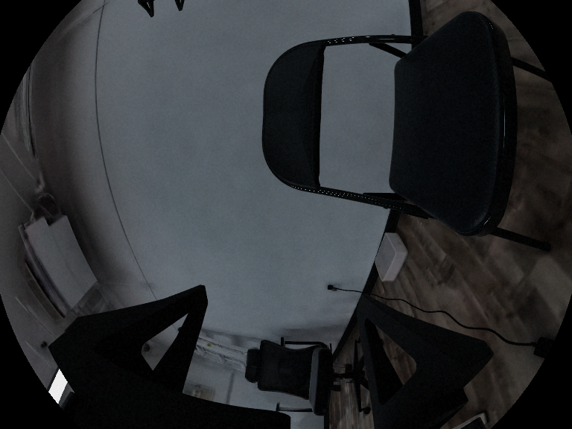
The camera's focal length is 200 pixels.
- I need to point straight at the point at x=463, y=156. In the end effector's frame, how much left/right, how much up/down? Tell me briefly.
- It's 0.275 m to the right and 0.099 m up.
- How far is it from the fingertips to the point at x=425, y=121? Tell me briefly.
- The point at x=425, y=121 lies roughly 0.436 m from the fingertips.
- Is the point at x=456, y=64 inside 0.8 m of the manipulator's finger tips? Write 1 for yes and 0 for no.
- 1
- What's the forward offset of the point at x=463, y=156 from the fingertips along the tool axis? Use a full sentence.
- Moving straight along its axis, the tool tip reaches the level of the point at x=463, y=156 after 0.159 m.
